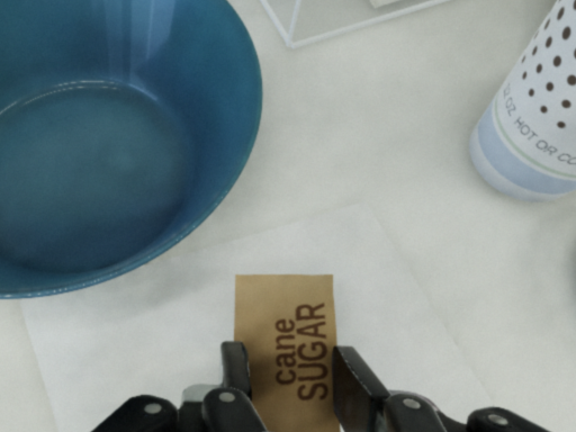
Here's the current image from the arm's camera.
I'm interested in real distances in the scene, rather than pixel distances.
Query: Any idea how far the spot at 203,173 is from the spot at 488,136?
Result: 14 cm
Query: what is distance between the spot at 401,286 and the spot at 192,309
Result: 10 cm
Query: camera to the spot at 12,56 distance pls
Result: 23 cm
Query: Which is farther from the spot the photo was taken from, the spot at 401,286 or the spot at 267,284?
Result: the spot at 401,286
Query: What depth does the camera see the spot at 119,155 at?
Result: 24 cm
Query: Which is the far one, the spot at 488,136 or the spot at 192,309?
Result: the spot at 488,136
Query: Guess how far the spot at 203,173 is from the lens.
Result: 22 cm
